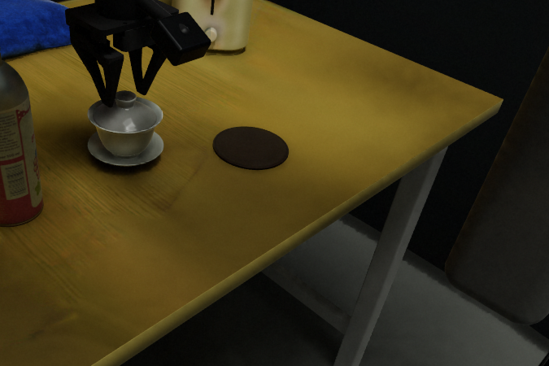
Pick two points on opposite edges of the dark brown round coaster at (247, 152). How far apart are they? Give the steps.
Physical size ≈ 9.9 cm
Edges: (212, 144), (288, 152)
Size in the image = √((288 − 212)² + (152 − 144)²) = 76 px
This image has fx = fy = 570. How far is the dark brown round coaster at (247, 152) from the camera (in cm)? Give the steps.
Depth = focal length × physical size / size in the image = 570 × 9.9 / 76 = 74.2 cm
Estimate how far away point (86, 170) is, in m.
0.68
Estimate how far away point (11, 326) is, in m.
0.49
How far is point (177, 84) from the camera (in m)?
0.86
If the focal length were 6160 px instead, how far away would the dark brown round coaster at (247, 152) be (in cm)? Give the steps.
Depth = focal length × physical size / size in the image = 6160 × 9.9 / 76 = 802.4 cm
